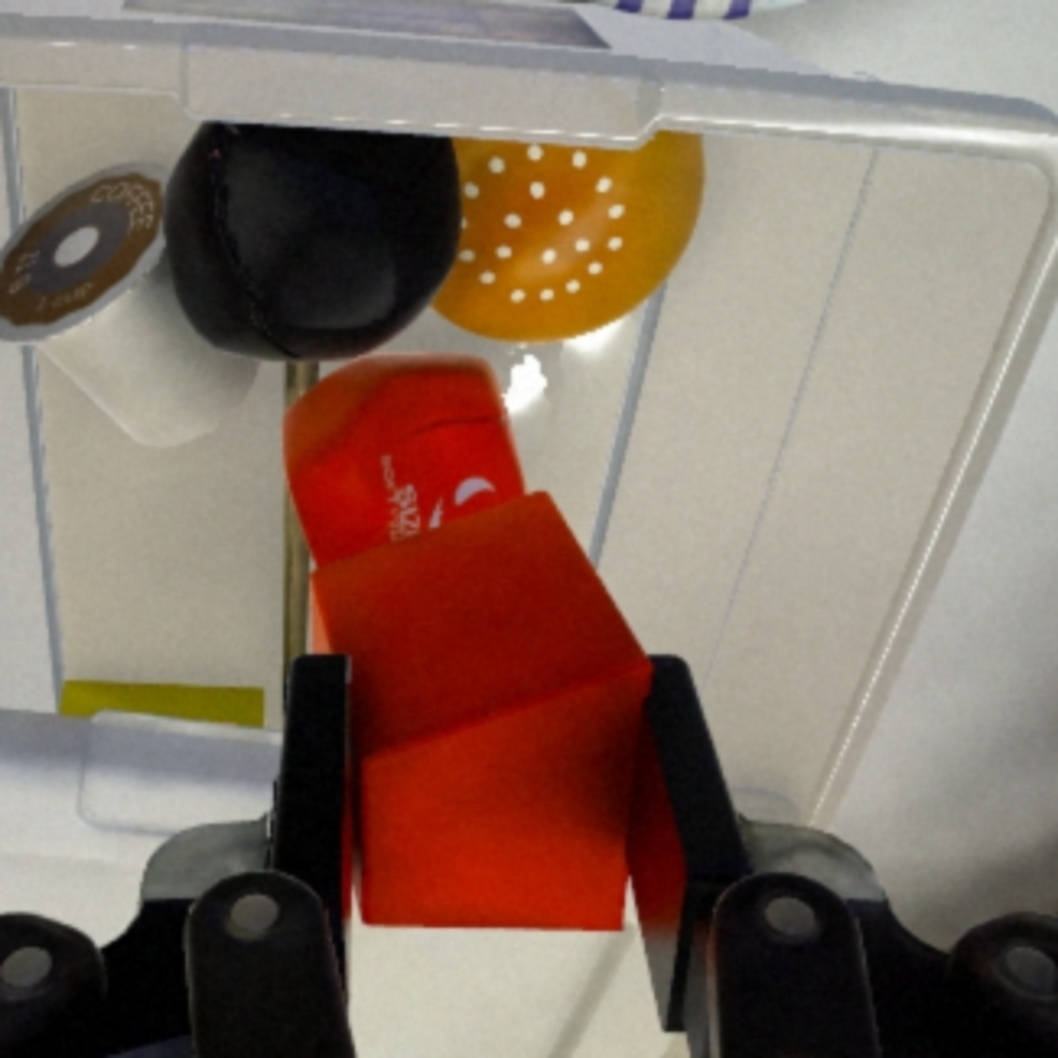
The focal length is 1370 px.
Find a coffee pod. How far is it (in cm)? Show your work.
Pixel: (167, 379)
Edge pixels: (55, 199), (167, 445)
Apparent size = √((167 - 55)² + (445 - 199)²) = 270 px
Actual size ≈ 5.9 cm
Distance from the camera = focal length × actual size / apparent size = 1370 × 5.9 / 270 = 29.9 cm
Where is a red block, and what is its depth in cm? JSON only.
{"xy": [441, 776], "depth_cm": 14.8}
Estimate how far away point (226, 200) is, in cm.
24.5
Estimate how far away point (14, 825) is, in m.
0.247
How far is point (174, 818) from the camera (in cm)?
24.8
